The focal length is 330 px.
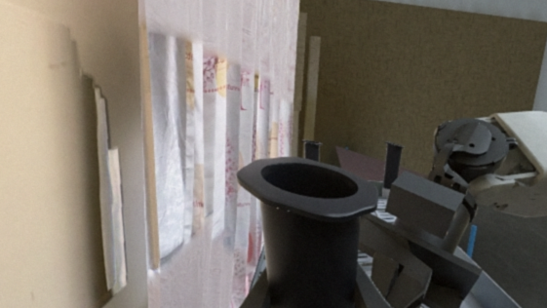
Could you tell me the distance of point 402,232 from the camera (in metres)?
0.257

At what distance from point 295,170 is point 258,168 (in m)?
0.018

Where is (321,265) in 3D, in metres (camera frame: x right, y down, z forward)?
(0.016, 0.035, 0.100)

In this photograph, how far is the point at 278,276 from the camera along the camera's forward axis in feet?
0.352

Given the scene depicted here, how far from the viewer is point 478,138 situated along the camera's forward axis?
287 millimetres

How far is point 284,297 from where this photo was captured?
0.109m

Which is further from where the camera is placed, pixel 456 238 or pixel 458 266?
pixel 456 238

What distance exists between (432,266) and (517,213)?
6.02 inches

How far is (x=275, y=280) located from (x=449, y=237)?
209mm

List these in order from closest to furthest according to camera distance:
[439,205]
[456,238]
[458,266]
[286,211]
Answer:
[286,211]
[439,205]
[458,266]
[456,238]

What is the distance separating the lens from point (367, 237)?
26.4 centimetres

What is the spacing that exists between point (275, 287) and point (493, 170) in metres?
0.270

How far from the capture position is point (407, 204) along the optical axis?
0.206m

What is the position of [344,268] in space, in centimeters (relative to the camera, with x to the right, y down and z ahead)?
(2.4, 3.8, 10.3)

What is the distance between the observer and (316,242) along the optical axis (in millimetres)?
97

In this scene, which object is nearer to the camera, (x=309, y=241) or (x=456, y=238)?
(x=309, y=241)

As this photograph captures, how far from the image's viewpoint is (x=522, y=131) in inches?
12.28
